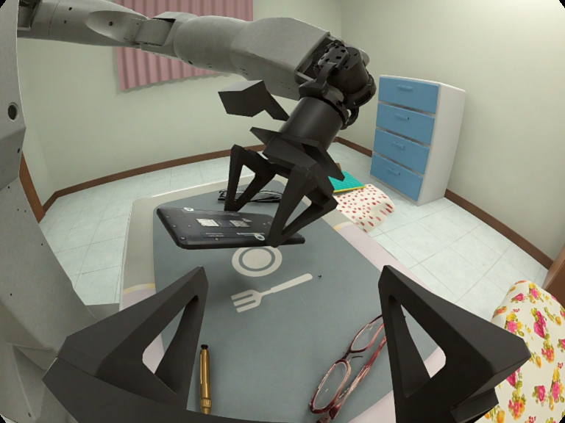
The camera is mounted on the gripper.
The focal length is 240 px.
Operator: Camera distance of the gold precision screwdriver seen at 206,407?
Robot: Depth: 15.5 centimetres.
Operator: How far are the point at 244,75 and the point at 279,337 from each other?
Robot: 35.5 centimetres or so.
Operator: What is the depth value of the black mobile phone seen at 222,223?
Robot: Around 22.5 centimetres.
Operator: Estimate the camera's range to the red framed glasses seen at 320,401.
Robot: Depth: 16.0 centimetres.
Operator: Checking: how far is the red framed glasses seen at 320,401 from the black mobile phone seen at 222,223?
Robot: The distance is about 18.9 centimetres.
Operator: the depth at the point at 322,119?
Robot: The point at 322,119 sits about 23.1 centimetres away.
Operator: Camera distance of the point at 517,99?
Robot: Roughly 91.3 centimetres.
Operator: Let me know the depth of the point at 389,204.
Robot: Roughly 146.3 centimetres.
